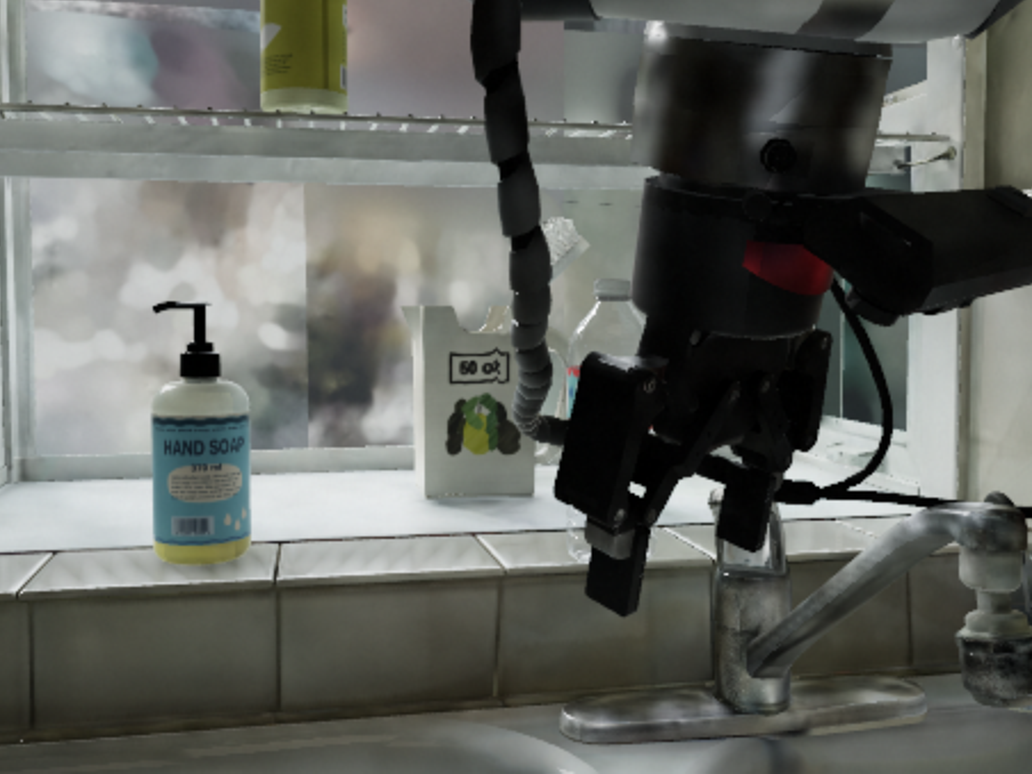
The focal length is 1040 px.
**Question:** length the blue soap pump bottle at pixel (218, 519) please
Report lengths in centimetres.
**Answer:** 12.8

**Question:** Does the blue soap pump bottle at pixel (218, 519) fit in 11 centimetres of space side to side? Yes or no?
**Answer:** yes

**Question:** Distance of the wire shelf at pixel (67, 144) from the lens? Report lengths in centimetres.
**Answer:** 82.3

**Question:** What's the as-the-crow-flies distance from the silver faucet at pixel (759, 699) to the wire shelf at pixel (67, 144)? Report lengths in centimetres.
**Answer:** 65.7

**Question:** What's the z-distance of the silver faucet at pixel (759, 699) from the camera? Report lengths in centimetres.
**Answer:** 65.4

